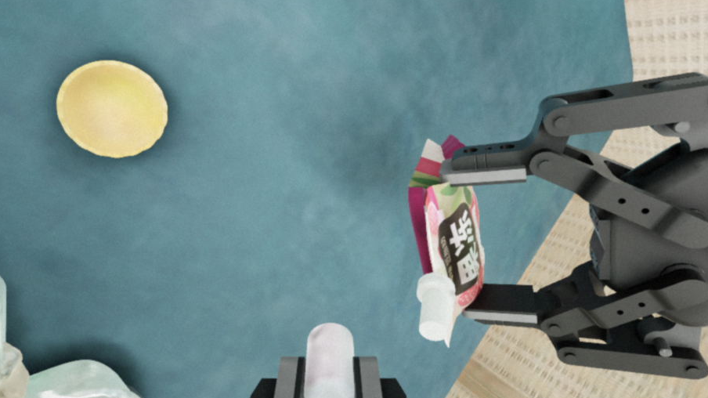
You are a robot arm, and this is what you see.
The range offset of point (x=284, y=241) beyond point (x=10, y=204) is 0.102 m.
The direct distance between the yellow scalloped cup at (x=124, y=105) and the drink pouch at (x=441, y=243) works out to 0.179 m.
Seen from the camera, the yellow scalloped cup at (x=124, y=105) lies at a depth of 0.190 m.
The camera sees the drink pouch at (x=441, y=243) at a depth of 0.183 m.
The distance between the lens and point (x=435, y=226) is 0.176 m.
